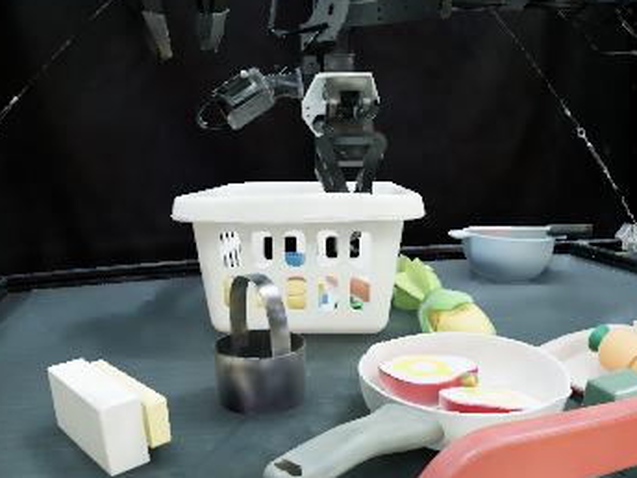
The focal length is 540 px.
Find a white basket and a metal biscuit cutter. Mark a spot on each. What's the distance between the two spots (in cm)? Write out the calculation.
White basket: pixel (350, 213), depth ≈ 38.0 cm
Metal biscuit cutter: pixel (271, 382), depth ≈ 29.6 cm
Difference in the image plane ≈ 12.0 cm
Depth difference = 38.0 − 29.6 = 8.4 cm
Distance = √(difference in the image plane² + depth difference²) = √(12.0² + 8.4²) = 14.6 cm
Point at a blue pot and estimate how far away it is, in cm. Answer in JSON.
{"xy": [478, 254], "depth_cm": 62.1}
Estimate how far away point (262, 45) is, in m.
0.642
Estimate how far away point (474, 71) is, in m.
0.725
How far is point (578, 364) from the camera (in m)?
0.352
